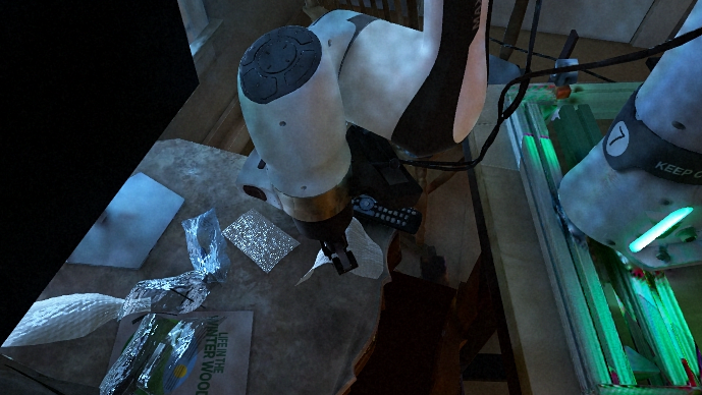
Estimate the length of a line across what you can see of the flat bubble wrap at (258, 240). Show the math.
Real size ≈ 7.8 cm
Edges: (246, 254), (273, 224)
Apparent size = sqrt((273 - 246)^2 + (254 - 224)^2) = 40 px
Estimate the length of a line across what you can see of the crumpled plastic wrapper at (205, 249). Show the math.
Real size ≈ 7.4 cm
Edges: (189, 255), (227, 242)
Apparent size = sqrt((227 - 189)^2 + (255 - 242)^2) = 40 px
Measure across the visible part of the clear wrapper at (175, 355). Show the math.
Real size ≈ 14.5 cm
Edges: (147, 394), (203, 317)
Apparent size = sqrt((203 - 147)^2 + (394 - 317)^2) = 95 px
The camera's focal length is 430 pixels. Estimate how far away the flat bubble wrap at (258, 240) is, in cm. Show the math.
Depth = focal length * real size / apparent size = 430 * 7.8 / 40 = 83.8 cm
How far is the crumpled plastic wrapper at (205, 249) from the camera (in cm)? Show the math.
Depth = focal length * real size / apparent size = 430 * 7.4 / 40 = 79.5 cm
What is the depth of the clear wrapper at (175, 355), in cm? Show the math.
Depth = focal length * real size / apparent size = 430 * 14.5 / 95 = 65.6 cm
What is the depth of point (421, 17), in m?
2.078
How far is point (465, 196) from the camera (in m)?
1.485
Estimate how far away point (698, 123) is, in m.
0.364
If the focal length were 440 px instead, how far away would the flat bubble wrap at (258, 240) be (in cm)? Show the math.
Depth = focal length * real size / apparent size = 440 * 7.8 / 40 = 85.8 cm
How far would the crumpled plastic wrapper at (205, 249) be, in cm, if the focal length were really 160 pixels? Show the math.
Depth = focal length * real size / apparent size = 160 * 7.4 / 40 = 29.6 cm
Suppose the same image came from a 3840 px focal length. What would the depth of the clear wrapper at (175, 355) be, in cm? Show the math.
Depth = focal length * real size / apparent size = 3840 * 14.5 / 95 = 586.1 cm
